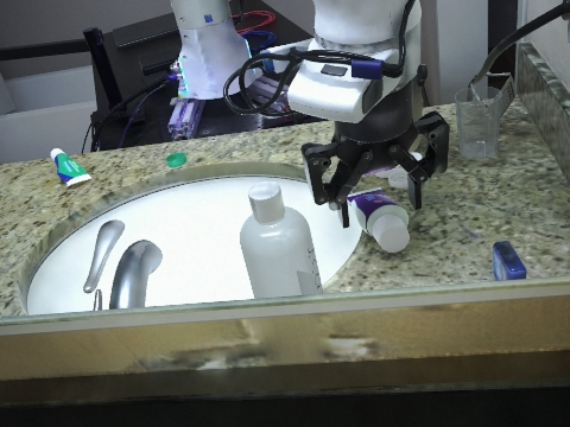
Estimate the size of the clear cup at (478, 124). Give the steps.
True size ≈ 8.9 cm
Endpoints: (478, 86), (478, 160)
Apparent size = 160 − 86 = 74 px
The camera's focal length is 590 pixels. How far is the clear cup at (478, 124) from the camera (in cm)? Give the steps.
Depth = focal length × true size ÷ apparent size = 590 × 8.9 ÷ 74 = 71.0 cm
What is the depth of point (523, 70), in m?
0.79
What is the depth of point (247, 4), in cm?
202.8
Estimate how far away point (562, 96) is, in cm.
64.8
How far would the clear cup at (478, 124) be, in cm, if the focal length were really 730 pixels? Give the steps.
Depth = focal length × true size ÷ apparent size = 730 × 8.9 ÷ 74 = 87.8 cm
